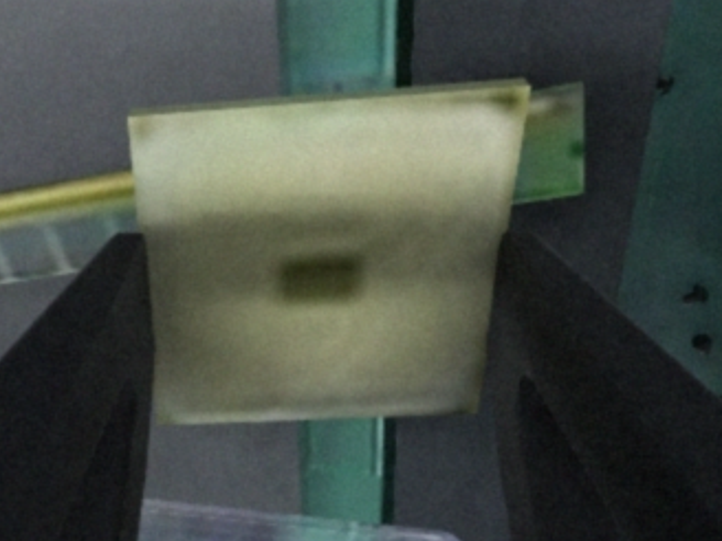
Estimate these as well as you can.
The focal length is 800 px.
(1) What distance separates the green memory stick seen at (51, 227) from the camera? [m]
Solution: around 0.14m
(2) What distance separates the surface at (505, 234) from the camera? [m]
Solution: around 0.09m
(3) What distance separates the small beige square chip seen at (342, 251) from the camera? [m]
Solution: around 0.09m
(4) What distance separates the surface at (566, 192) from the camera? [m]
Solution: around 0.13m
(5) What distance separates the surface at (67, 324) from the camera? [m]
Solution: around 0.06m
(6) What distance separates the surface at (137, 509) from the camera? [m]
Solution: around 0.08m
